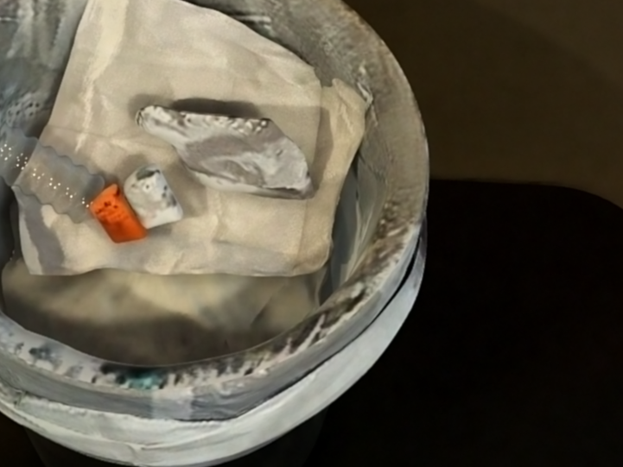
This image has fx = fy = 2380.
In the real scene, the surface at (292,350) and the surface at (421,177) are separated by 0.4 ft, point to point.
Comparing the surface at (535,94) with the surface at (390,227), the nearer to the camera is the surface at (390,227).
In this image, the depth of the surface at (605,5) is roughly 4.6 ft.
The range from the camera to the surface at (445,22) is 4.7 ft.
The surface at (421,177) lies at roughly 4.0 ft from the camera.
